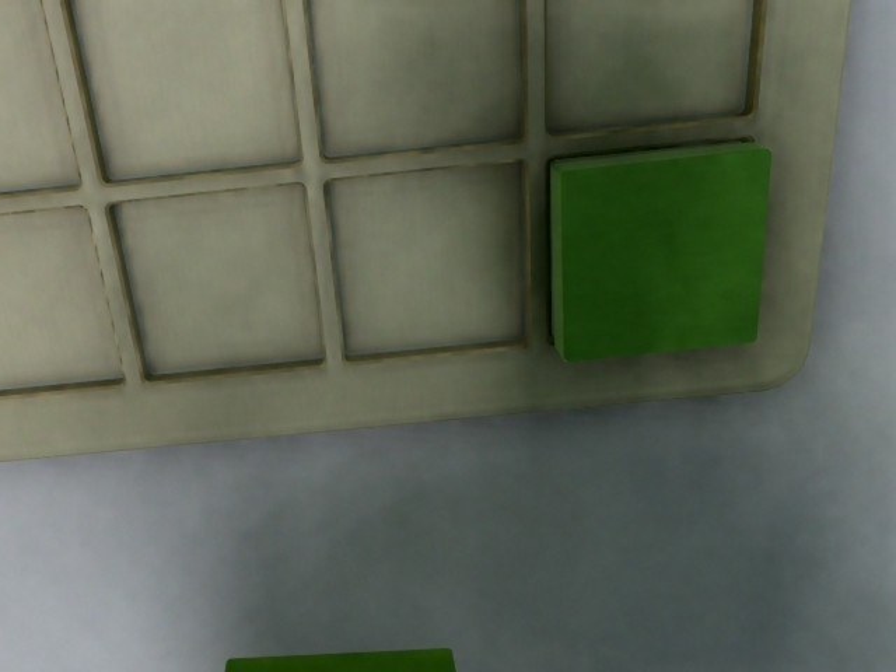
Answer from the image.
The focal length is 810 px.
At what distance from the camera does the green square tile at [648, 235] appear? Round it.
Estimated at 10 cm.
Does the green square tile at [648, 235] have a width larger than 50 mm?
No
